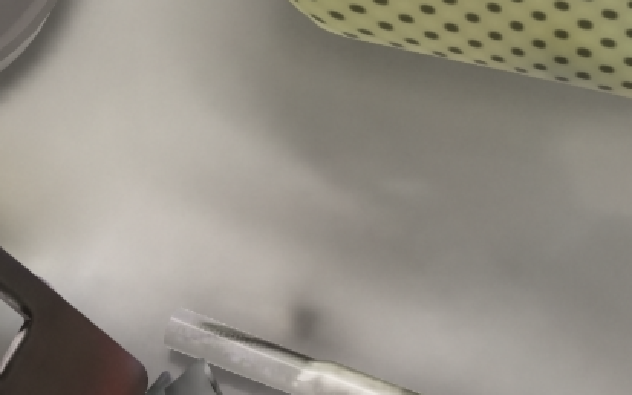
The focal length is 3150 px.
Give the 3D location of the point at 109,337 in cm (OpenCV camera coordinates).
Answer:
(-3.8, 2.6, 58.6)

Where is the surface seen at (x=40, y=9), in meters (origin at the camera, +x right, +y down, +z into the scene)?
(-0.055, -0.037, 0.632)

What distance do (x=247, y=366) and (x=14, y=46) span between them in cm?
8.5

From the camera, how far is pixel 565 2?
1.917 ft

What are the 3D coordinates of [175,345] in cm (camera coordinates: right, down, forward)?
(-2.7, 2.8, 59.8)

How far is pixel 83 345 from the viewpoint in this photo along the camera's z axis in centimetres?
58.2

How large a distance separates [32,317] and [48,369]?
10mm

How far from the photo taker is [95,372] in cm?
58.3

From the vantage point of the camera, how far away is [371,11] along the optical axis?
1.991 ft

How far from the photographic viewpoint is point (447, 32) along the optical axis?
0.607m

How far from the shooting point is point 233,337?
595mm

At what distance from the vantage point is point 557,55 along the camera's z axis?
0.603 metres

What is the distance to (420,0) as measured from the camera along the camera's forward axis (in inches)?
23.55

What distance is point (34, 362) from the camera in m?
0.574
